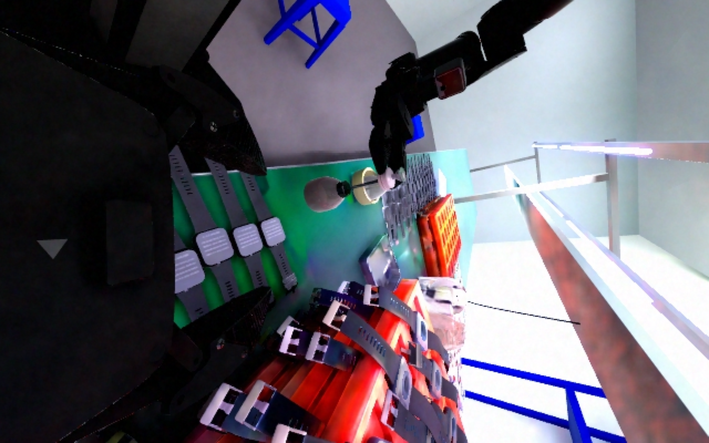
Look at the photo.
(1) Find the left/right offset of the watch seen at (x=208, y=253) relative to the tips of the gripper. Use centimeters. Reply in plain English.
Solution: The off-center distance of the watch seen at (x=208, y=253) from the gripper centerline is 10.4cm left.
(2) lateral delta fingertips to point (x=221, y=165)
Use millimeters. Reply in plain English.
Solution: The horizontal offset in the image from the tool tip to point (x=221, y=165) is 112mm left.
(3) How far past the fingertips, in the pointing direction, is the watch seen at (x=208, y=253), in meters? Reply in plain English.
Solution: Looking down the gripper's axis, the fingertips are behind the watch seen at (x=208, y=253) by 0.047m.
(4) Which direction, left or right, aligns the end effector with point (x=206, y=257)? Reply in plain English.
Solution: The lateral correction needed for point (x=206, y=257) is to the left.
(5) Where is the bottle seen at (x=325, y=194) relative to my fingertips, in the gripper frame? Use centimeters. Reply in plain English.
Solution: In gripper coordinates, the offset from the fingertips to the bottle seen at (x=325, y=194) is 0.6cm right, 6.0cm up and 18.5cm forward.
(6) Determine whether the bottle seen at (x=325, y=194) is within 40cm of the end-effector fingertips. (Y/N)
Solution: Y
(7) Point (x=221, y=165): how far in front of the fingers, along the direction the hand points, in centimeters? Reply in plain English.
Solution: Projected onto the approach axis, the distance from the fingertips to point (x=221, y=165) comes to 7.6cm.
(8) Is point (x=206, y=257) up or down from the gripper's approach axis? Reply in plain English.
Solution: In the gripper's frame, pointing straight at point (x=206, y=257) requires the gripper to move down.
